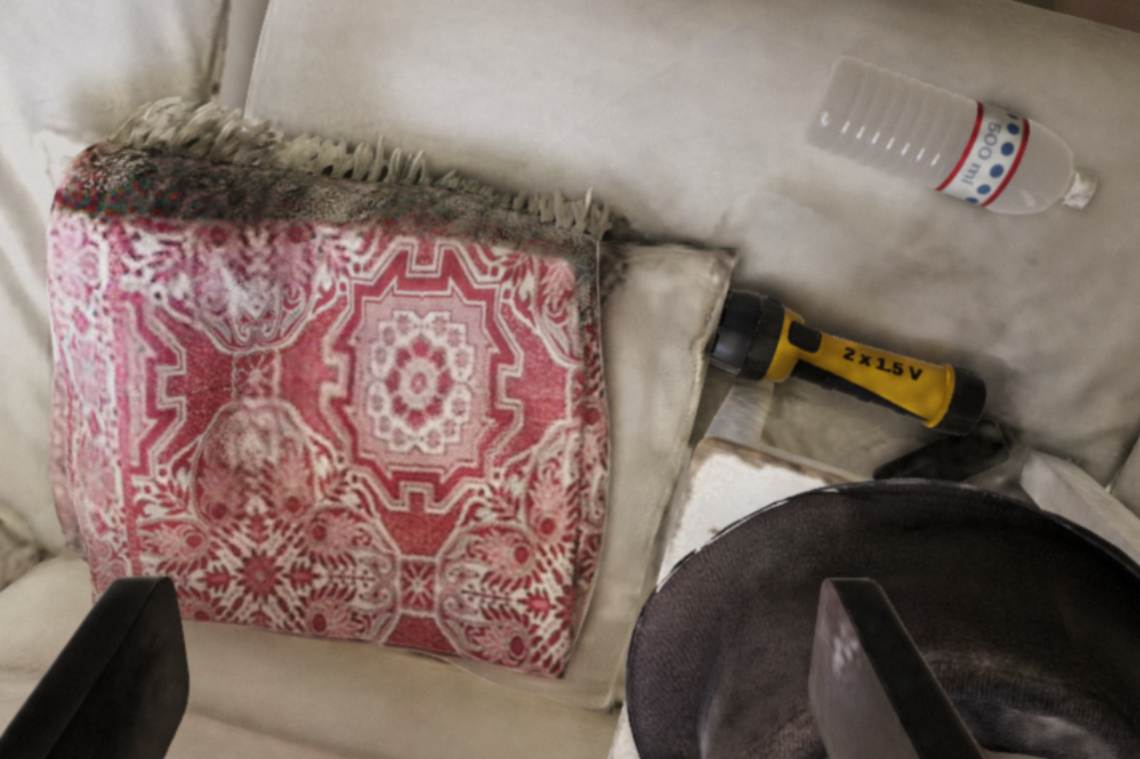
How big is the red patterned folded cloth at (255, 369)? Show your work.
Real size ≈ 39.2 cm
Edge pixels: (56, 339), (609, 423)
Size in the image = √((609 − 56)² + (423 − 339)²) = 559 px
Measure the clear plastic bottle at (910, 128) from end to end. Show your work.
Real size ≈ 17.8 cm
Edge pixels: (821, 97), (1074, 187)
Size in the image = √((1074 − 821)² + (187 − 97)²) = 269 px
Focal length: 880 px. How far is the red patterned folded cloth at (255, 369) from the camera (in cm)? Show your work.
Depth = focal length × real size / size in the image = 880 × 39.2 / 559 = 61.7 cm
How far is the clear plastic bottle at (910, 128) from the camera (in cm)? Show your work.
Depth = focal length × real size / size in the image = 880 × 17.8 / 269 = 58.2 cm
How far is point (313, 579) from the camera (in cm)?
69.7
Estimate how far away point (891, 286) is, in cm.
66.6
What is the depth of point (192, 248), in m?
0.59
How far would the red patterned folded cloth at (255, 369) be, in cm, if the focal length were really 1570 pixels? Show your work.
Depth = focal length × real size / size in the image = 1570 × 39.2 / 559 = 110.1 cm
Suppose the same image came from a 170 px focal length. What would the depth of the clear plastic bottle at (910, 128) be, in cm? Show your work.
Depth = focal length × real size / size in the image = 170 × 17.8 / 269 = 11.2 cm
